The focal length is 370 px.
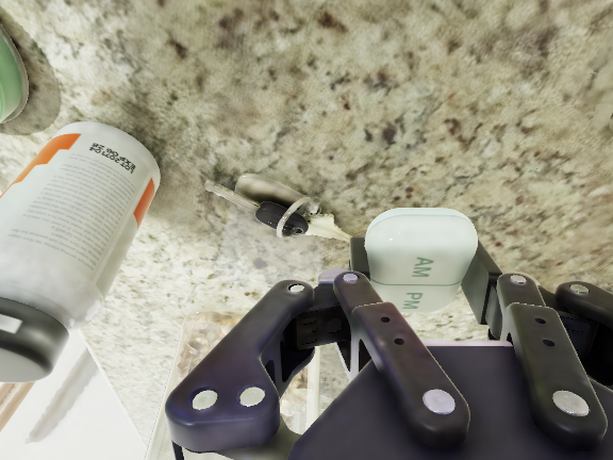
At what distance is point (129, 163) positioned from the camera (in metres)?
0.173

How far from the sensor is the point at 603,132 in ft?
0.551

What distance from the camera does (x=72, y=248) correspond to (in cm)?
13.7

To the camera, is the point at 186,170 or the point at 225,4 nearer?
the point at 225,4

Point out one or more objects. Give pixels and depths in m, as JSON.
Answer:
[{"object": "keys", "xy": [270, 206], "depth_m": 0.201}, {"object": "white pill bottle", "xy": [83, 229], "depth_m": 0.143}]

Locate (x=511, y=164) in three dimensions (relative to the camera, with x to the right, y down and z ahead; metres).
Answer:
(0.107, -0.034, 0.184)

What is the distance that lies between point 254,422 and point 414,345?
0.039 metres

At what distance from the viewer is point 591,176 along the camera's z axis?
0.614 feet

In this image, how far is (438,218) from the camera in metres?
0.136

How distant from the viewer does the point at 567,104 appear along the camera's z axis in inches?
6.25

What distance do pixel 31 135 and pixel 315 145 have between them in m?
0.139

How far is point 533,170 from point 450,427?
6.60 inches

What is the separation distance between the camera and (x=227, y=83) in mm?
161

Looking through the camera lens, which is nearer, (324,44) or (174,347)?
(324,44)

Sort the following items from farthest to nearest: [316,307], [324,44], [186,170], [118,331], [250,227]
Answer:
[118,331] → [250,227] → [186,170] → [324,44] → [316,307]

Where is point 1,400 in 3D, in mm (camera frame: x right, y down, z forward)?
(-573, 322, 722)

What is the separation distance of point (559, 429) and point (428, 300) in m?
0.096

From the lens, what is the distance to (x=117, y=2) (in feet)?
0.459
